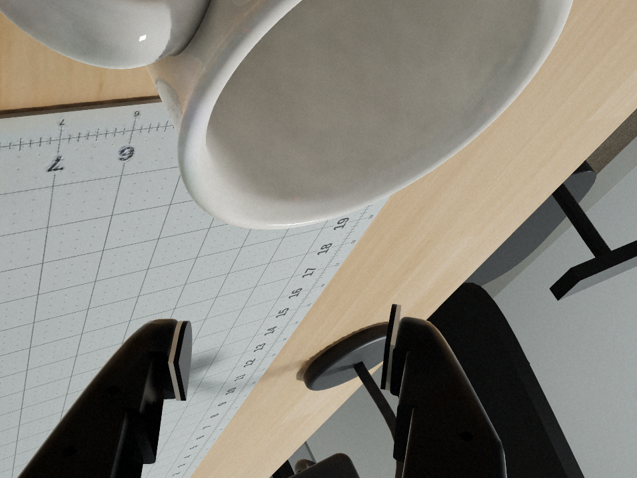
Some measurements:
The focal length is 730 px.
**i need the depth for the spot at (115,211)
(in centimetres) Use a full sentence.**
From where the picture was taken, the spot at (115,211) is about 29.1 centimetres away.

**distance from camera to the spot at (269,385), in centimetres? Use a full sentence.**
The range from the camera to the spot at (269,385) is 62.6 centimetres.

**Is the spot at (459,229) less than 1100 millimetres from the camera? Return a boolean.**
true

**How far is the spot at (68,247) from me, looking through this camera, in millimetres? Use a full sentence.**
Along the camera's viewing axis, the spot at (68,247) is 296 millimetres out.

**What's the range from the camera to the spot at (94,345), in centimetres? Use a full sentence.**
In this image, the depth of the spot at (94,345) is roughly 38.5 centimetres.

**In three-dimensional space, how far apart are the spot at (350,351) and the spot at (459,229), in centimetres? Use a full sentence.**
In the real scene, the spot at (350,351) and the spot at (459,229) are separated by 15.3 centimetres, point to point.

